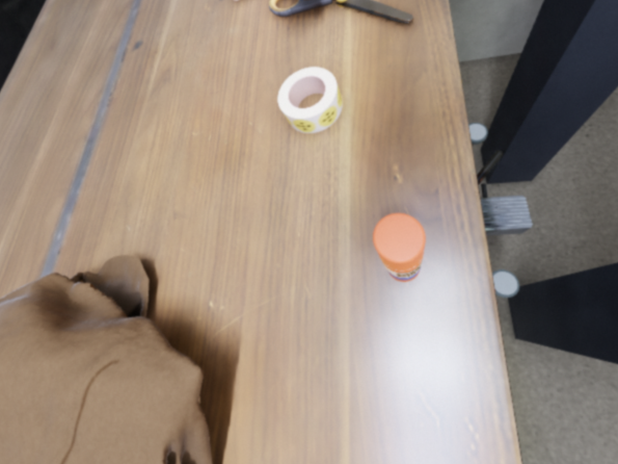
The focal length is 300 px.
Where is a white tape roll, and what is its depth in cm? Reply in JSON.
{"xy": [319, 120], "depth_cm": 30.3}
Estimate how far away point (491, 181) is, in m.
1.069
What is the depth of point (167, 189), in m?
0.349
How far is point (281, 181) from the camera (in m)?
0.311
